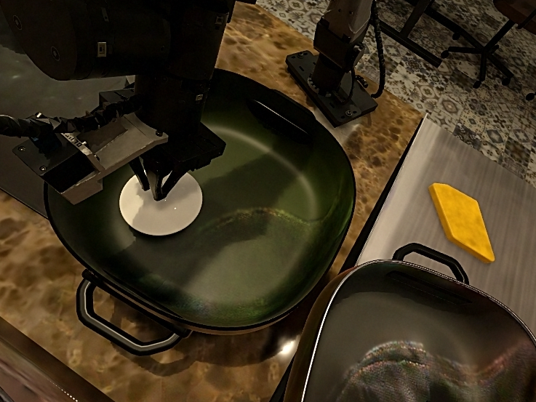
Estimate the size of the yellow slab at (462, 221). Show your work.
Real size ≈ 16.1 cm
Edges: (449, 185), (475, 257)
Size in the image = √((475 - 449)² + (257 - 185)²) = 77 px
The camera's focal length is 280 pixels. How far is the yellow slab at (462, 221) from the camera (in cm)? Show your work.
Depth = focal length · real size / size in the image = 280 · 16.1 / 77 = 58.5 cm
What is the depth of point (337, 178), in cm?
40.5
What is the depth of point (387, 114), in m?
0.65
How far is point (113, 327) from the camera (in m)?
0.28
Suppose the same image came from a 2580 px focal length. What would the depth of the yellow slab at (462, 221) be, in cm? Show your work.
Depth = focal length · real size / size in the image = 2580 · 16.1 / 77 = 539.5 cm
